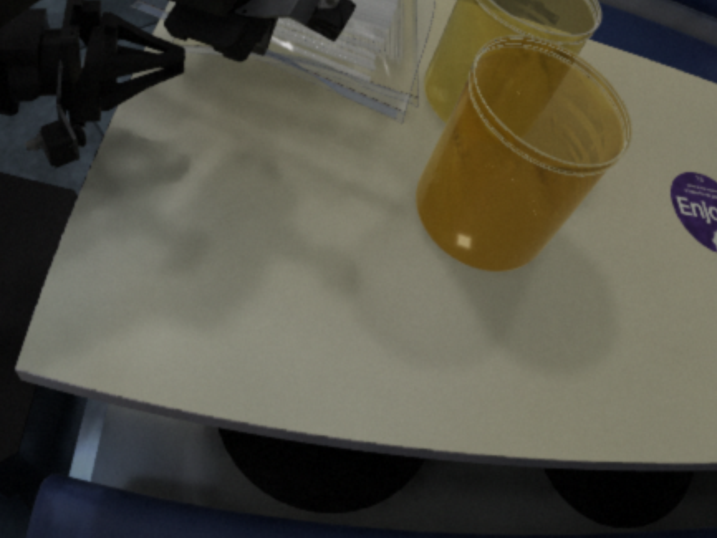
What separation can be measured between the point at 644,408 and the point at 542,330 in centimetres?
12.4

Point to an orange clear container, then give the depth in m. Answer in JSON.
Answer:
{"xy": [497, 191], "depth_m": 0.500}

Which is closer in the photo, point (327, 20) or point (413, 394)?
point (327, 20)

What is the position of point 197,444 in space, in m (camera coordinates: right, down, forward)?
(-0.305, 0.339, 1.195)

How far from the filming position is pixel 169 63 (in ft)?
1.669

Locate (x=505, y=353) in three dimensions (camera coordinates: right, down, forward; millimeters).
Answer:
(127, 75, 556)

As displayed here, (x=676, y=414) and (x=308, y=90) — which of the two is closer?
(x=676, y=414)

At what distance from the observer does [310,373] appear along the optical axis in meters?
0.507

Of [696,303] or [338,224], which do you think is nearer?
[338,224]

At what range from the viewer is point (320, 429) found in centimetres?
48.5

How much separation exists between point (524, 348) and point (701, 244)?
294 mm

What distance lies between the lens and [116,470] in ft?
3.703

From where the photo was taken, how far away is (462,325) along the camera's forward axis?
1.840ft

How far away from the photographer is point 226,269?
0.535m

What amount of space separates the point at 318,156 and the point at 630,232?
34.4 cm

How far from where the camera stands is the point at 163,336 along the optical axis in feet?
1.614

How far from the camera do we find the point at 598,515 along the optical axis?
128.1 centimetres

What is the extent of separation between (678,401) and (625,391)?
0.205 ft
